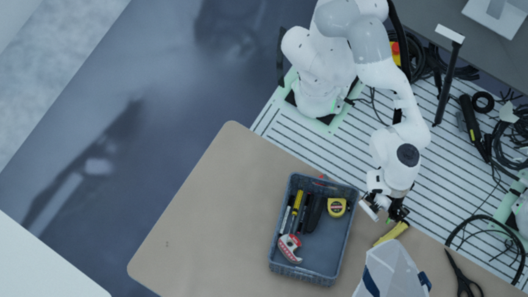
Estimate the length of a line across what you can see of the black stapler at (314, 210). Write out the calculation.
True size ≈ 11.7 cm
Opposite edges: (309, 233), (318, 197)
Size in pixels = √((318 − 309)² + (233 − 197)²) = 37 px
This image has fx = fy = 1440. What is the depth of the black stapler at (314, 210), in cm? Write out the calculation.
Depth = focal length × true size / size in pixels = 1440 × 11.7 / 37 = 455.4 cm
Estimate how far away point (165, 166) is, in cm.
550.5
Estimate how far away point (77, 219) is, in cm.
542.3
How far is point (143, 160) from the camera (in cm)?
551.6
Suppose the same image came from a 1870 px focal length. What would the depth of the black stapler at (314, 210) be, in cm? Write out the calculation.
Depth = focal length × true size / size in pixels = 1870 × 11.7 / 37 = 591.3 cm
